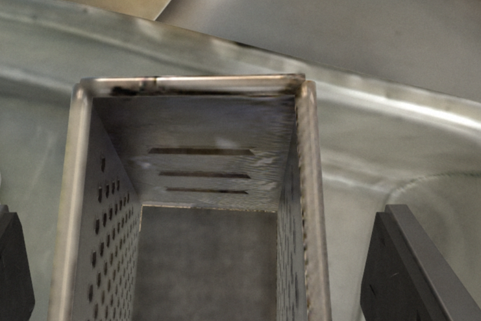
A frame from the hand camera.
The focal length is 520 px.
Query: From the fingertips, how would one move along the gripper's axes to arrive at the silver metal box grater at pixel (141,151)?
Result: Left by 1.4 cm, up by 0.8 cm, forward by 3.0 cm.
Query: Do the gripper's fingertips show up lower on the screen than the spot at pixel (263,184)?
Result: Yes.
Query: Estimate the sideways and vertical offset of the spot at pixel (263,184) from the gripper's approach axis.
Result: Right by 2.0 cm, down by 2.0 cm.
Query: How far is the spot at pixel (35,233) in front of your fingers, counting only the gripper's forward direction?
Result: ~10.5 cm.
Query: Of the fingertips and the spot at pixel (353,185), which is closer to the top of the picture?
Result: The spot at pixel (353,185).
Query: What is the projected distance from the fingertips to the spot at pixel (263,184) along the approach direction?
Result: ~6.0 cm.
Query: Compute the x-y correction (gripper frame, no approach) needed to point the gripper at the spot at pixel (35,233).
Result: Left by 7.5 cm, down by 7.5 cm.
